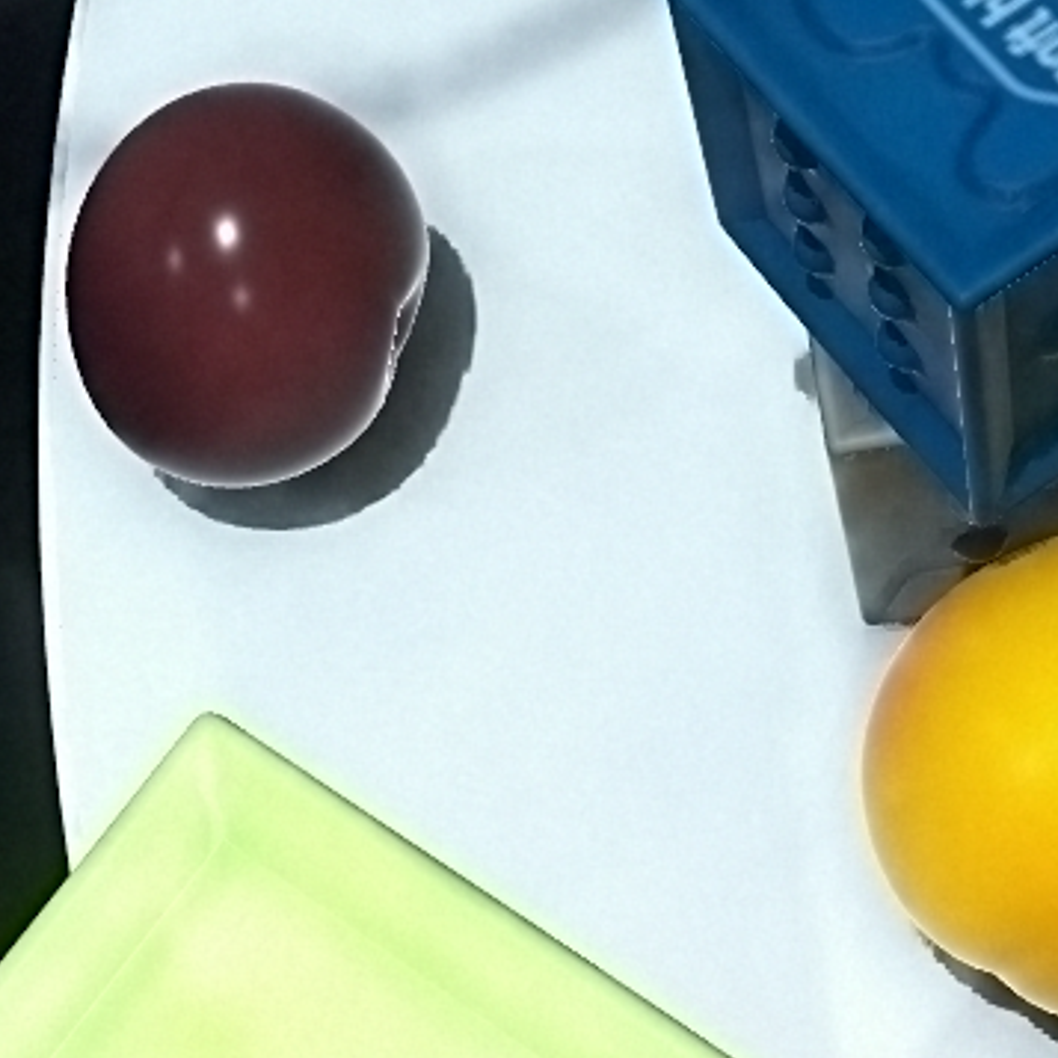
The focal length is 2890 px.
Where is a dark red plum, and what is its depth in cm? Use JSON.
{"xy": [259, 238], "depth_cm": 37.1}
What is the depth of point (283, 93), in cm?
38.6
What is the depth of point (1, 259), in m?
1.350
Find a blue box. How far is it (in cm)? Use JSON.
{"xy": [1006, 161], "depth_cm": 29.3}
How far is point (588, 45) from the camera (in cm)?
44.0
